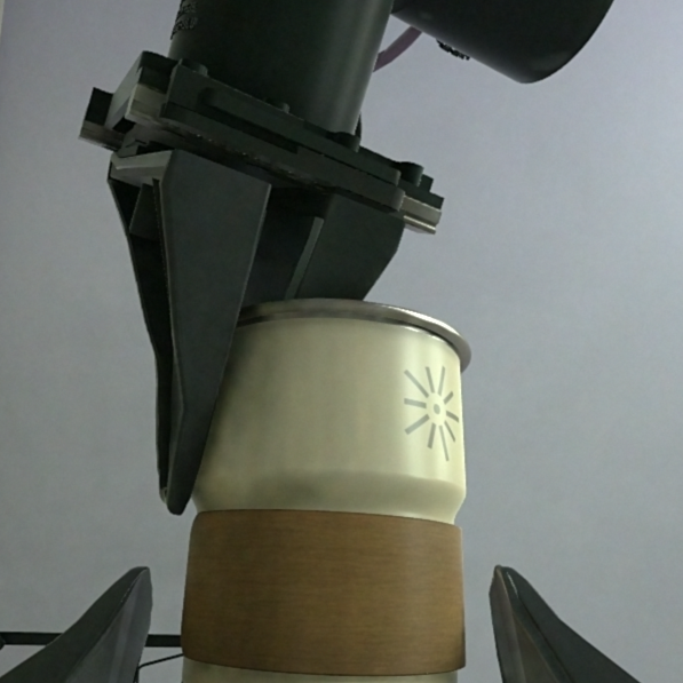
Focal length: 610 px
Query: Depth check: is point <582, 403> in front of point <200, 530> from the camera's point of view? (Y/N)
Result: N.
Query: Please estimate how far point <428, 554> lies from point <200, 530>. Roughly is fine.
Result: Close to 5 cm.
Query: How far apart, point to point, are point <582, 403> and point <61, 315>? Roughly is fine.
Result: It's about 54 cm.
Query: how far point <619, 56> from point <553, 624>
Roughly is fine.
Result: roughly 73 cm
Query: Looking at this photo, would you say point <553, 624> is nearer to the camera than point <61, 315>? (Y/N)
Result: Y.
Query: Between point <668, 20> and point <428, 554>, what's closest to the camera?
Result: Should be point <428, 554>.
